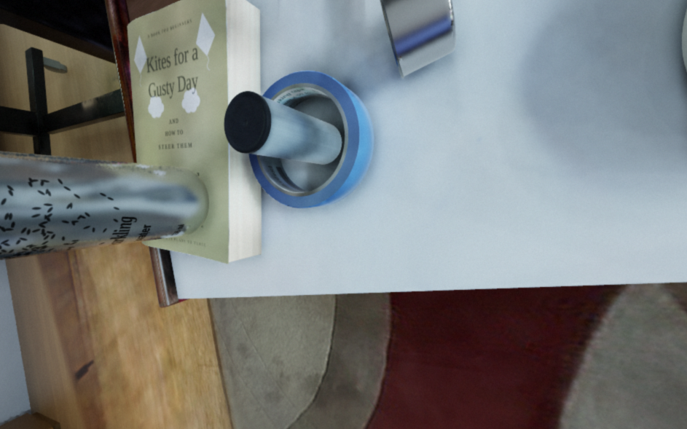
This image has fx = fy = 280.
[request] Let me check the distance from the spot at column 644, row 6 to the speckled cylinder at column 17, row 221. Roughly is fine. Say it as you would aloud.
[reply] Twelve inches
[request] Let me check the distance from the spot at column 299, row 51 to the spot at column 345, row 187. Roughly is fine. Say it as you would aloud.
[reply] Five inches
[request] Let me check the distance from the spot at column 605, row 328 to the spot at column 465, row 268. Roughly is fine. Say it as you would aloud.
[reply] Nineteen inches
